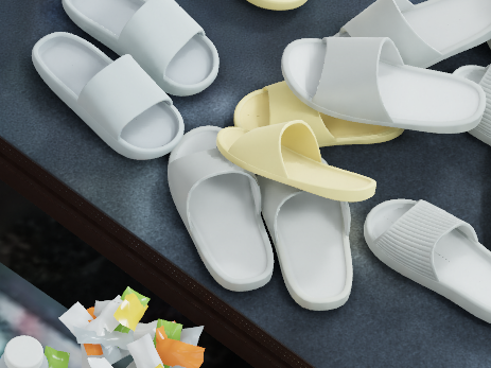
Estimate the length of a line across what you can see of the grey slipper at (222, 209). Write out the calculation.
Real span ≈ 11.0 cm
Opposite edges: (186, 227), (260, 191)
Span in pixels = √((260 - 186)² + (227 - 191)²) = 82 px
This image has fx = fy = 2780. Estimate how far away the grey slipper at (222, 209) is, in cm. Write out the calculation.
Depth = focal length × real span / span in pixels = 2780 × 11.0 / 82 = 372.9 cm
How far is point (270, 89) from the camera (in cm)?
384.0
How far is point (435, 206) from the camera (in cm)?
373.5
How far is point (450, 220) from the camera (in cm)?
369.7
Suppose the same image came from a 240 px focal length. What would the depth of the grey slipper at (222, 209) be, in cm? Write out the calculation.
Depth = focal length × real span / span in pixels = 240 × 11.0 / 82 = 32.2 cm
